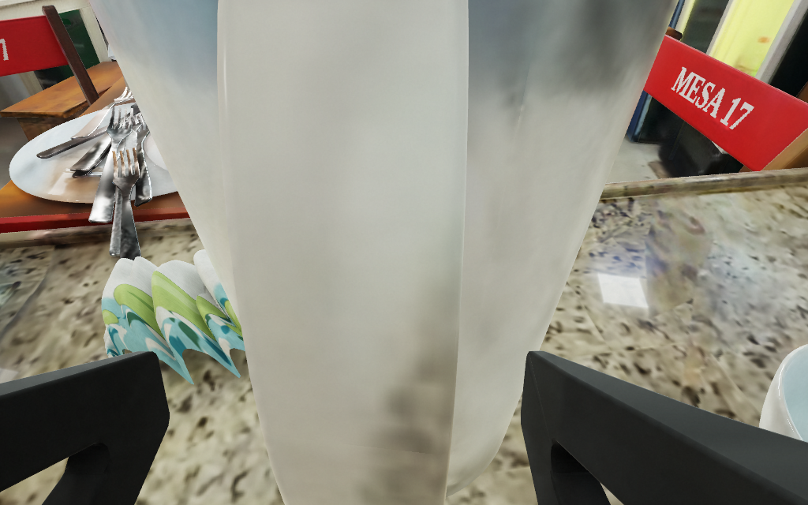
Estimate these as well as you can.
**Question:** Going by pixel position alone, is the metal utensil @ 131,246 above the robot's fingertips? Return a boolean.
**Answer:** True.

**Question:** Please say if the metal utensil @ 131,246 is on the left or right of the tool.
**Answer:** Left.

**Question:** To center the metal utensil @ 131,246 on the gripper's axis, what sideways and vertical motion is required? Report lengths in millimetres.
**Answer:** Left 217 mm, down 68 mm.

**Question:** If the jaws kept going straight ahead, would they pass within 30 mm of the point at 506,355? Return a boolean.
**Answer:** False

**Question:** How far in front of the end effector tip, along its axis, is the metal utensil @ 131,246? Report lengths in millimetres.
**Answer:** 286 mm.

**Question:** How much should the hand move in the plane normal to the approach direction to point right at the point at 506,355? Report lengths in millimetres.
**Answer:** Right 45 mm, down 36 mm.

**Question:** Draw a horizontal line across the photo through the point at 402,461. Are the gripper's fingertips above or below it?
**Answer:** Above.

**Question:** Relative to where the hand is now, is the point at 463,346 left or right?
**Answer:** Right.

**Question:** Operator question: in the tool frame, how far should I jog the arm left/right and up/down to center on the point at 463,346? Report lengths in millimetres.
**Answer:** Right 28 mm, down 24 mm.

